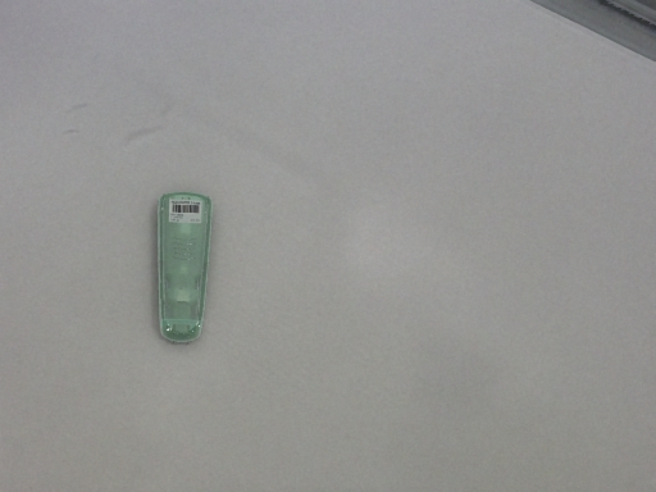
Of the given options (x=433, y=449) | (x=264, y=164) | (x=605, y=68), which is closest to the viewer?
(x=433, y=449)

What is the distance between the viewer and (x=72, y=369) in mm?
858

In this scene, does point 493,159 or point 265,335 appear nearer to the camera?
point 265,335

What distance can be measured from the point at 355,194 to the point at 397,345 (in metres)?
0.096

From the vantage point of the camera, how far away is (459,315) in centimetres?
90.1

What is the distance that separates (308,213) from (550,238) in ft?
0.431

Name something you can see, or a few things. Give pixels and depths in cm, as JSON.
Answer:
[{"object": "translucent green case", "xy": [173, 253], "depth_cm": 88.7}]

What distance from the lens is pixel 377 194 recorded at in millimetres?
939

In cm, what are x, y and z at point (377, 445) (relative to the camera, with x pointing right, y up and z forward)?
(2.4, -9.8, 85.3)

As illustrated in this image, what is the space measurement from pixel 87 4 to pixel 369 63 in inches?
6.48

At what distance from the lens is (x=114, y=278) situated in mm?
891

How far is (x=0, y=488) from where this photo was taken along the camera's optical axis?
0.818 metres

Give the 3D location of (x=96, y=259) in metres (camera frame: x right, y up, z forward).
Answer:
(-0.119, -0.007, 0.896)

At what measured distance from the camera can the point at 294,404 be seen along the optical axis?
2.824ft

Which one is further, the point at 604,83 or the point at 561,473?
the point at 604,83

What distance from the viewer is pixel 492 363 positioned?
0.887 m

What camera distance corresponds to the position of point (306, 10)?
1.008 meters

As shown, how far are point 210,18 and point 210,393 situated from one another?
0.246 meters
